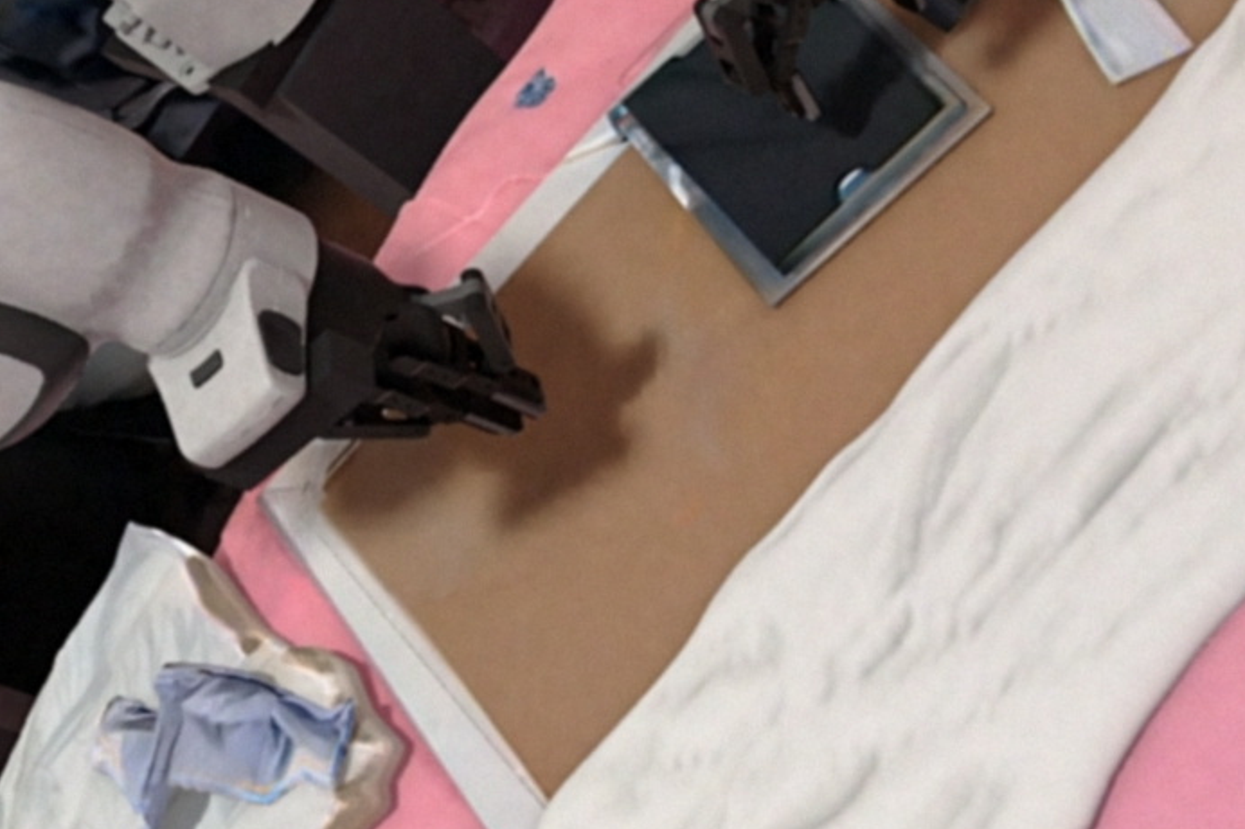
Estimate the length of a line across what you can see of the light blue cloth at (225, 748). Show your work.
Physical size ≈ 7.7 cm
Edges: (200, 663), (241, 799)
Apparent size = √((241 - 200)² + (799 - 663)²) = 142 px
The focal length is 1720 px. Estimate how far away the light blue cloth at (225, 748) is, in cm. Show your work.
Depth = focal length × physical size / apparent size = 1720 × 7.7 / 142 = 93.3 cm
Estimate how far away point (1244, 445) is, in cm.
79.3
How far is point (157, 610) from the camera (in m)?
1.05
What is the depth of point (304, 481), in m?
1.09
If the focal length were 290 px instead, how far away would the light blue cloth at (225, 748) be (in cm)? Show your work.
Depth = focal length × physical size / apparent size = 290 × 7.7 / 142 = 15.7 cm
